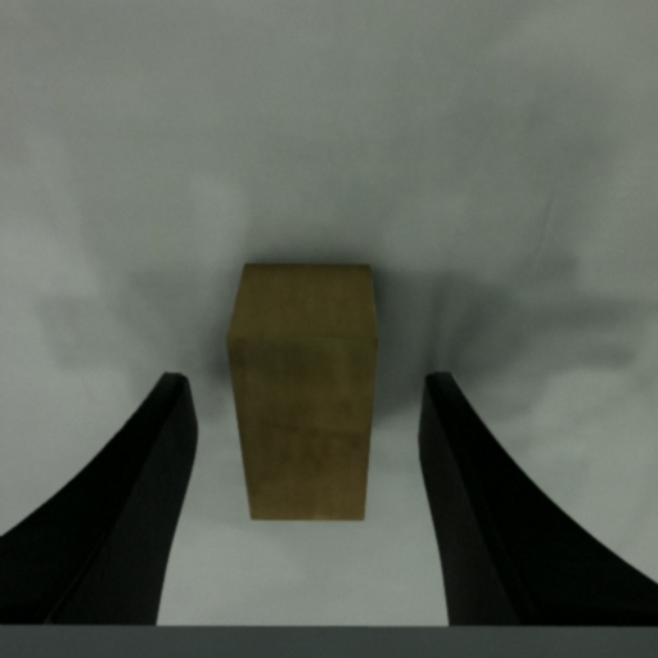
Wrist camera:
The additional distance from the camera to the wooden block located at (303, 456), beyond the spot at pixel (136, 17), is 0.028 meters.
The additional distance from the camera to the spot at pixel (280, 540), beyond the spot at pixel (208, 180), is 0.082 meters.
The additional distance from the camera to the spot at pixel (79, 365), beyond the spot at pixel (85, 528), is 0.058 meters.
